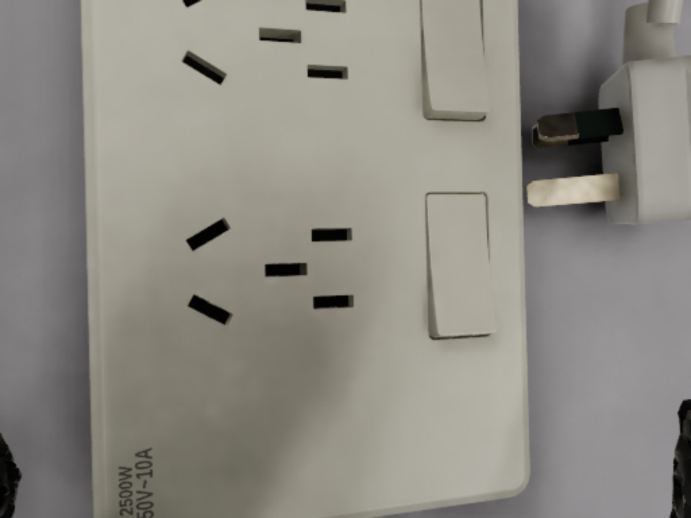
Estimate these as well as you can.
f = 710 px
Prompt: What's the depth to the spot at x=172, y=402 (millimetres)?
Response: 124mm.

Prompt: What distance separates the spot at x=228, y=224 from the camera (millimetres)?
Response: 128mm.

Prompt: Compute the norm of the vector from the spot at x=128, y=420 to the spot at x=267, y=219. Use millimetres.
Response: 43mm.

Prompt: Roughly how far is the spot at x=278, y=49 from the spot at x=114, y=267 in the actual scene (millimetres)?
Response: 50mm.

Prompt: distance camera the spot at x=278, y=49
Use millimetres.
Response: 131mm.

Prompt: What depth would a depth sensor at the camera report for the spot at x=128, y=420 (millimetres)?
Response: 122mm.

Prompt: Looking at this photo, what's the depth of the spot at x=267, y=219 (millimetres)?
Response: 130mm.

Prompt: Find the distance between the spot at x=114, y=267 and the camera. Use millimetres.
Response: 122mm.

